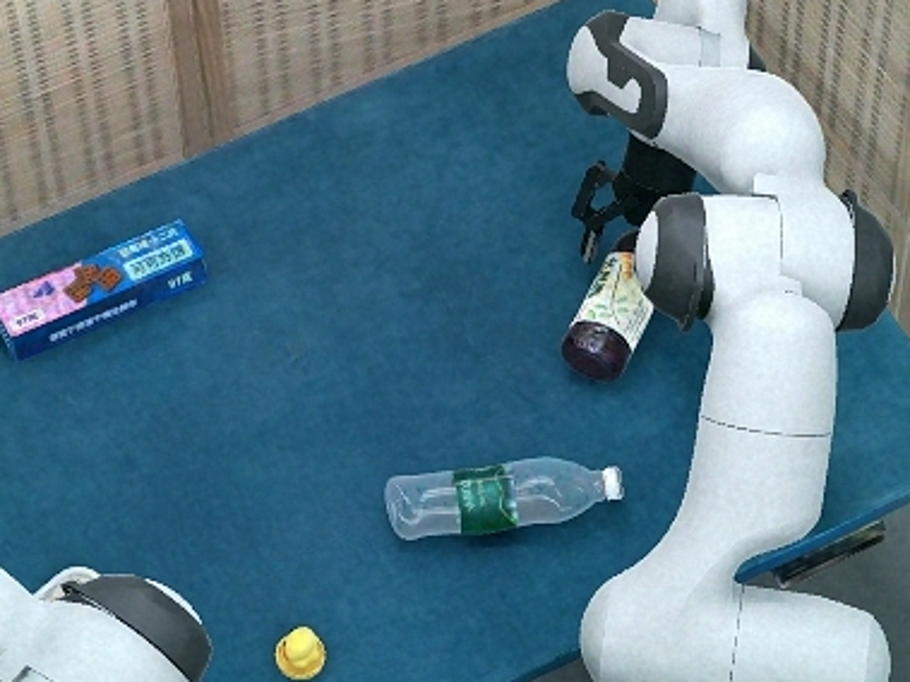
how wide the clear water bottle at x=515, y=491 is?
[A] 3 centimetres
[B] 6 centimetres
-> [B]
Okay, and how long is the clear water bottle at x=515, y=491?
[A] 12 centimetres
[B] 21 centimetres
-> [B]
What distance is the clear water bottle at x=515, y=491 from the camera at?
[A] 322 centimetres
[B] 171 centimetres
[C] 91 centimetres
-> [A]
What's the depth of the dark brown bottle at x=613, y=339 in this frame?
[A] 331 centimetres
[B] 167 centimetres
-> [A]
